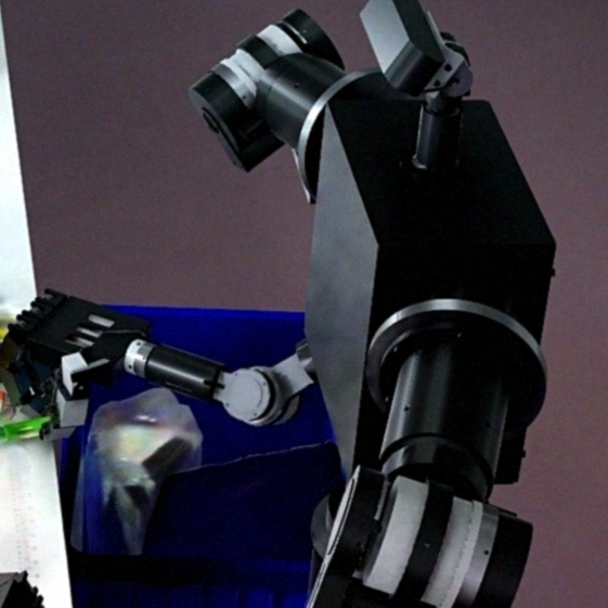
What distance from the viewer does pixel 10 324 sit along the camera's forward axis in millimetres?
2995

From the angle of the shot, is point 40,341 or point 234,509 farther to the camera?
point 234,509

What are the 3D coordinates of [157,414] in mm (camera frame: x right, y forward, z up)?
(-208, 3474, -157)

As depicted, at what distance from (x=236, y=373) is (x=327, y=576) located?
2.868 feet

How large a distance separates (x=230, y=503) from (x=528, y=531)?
1.240 meters

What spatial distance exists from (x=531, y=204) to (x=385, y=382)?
0.238 metres

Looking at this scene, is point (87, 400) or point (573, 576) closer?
point (87, 400)

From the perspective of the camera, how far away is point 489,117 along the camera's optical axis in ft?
8.143

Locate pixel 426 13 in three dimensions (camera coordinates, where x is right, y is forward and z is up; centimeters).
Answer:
(11.6, 232.5, 27.6)

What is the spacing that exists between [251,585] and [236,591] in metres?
0.023

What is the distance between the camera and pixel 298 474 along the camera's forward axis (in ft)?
10.947

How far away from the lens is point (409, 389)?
2.173 meters

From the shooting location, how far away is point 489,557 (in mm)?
2032

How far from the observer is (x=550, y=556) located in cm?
414.6

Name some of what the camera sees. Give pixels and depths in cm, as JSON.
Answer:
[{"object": "green lighter", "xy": [14, 429], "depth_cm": 302.8}]

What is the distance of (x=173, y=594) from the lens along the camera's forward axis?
10.160ft

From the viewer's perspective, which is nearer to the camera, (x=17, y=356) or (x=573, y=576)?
(x=17, y=356)

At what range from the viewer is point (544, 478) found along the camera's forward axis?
4334mm
